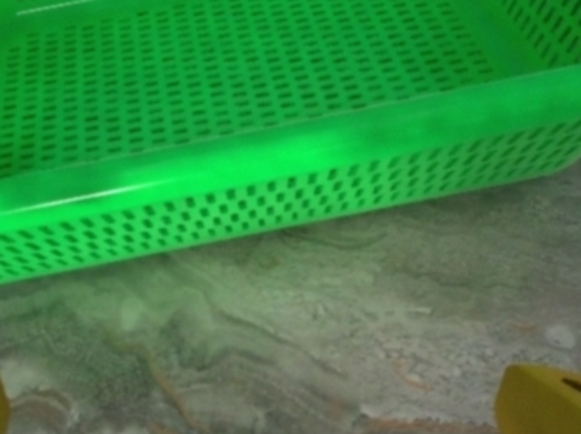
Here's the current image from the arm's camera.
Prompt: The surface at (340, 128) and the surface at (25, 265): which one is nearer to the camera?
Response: The surface at (340, 128).

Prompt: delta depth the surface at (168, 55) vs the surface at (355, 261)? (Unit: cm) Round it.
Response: 7 centimetres.

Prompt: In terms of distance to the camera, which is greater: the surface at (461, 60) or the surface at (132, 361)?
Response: The surface at (461, 60).

